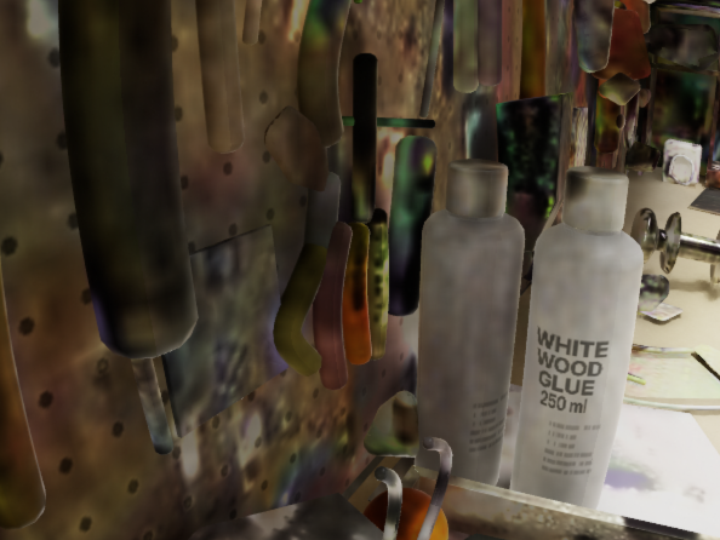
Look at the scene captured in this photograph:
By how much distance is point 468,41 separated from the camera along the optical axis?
1.338 ft

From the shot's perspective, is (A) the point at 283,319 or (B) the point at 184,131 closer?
(B) the point at 184,131

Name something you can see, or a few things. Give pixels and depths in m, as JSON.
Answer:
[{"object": "white bottle", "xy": [587, 339], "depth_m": 0.284}]

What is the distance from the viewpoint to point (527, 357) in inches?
12.32

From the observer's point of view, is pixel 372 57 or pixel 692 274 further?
pixel 692 274

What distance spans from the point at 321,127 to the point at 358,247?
65 millimetres

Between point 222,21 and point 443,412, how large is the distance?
0.690ft

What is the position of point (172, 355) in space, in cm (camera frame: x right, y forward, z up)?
(-6.9, 23.8, -3.0)

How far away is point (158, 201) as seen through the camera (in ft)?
0.574

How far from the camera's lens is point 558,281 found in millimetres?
282

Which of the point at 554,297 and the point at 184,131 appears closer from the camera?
the point at 184,131

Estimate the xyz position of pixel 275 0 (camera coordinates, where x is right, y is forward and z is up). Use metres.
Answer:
(-0.036, 0.268, 0.114)

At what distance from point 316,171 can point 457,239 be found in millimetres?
69

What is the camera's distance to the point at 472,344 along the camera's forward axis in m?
0.310

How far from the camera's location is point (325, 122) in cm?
28.5

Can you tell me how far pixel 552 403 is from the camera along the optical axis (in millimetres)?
301

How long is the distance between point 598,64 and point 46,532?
23.56 inches

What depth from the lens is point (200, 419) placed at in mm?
256
